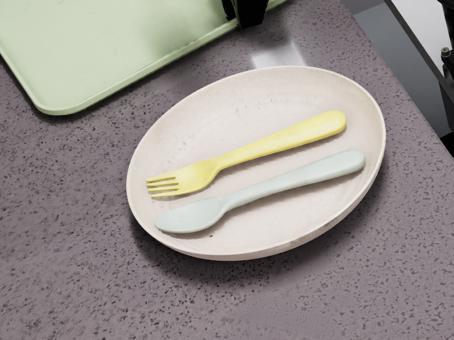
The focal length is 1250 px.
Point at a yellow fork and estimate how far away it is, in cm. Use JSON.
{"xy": [186, 179], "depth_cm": 94.1}
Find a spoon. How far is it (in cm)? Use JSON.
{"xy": [189, 219], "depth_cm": 90.6}
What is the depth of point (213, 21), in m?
1.09
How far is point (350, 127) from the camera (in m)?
0.94
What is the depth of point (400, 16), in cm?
121.1
